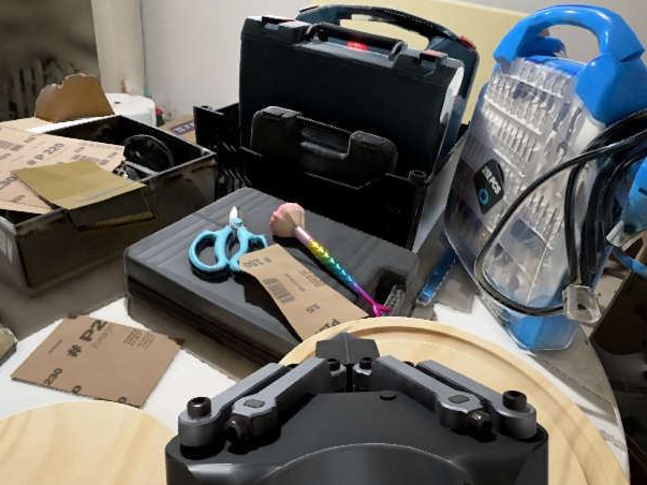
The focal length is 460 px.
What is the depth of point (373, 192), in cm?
62.0
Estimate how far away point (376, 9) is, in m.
0.789
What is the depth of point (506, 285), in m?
0.562
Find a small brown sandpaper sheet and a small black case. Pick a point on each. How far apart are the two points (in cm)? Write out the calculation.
Small brown sandpaper sheet: pixel (98, 366), depth: about 44.2 cm
Small black case: pixel (283, 125), depth: about 65.3 cm
Difference in the image plane: about 31.4 cm
Depth difference = 65.3 - 44.2 = 21.1 cm
Distance = sqrt(difference in the image plane^2 + depth difference^2) = sqrt(31.4^2 + 21.1^2) = 37.8 cm
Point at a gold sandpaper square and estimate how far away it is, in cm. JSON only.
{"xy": [85, 180], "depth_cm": 56.8}
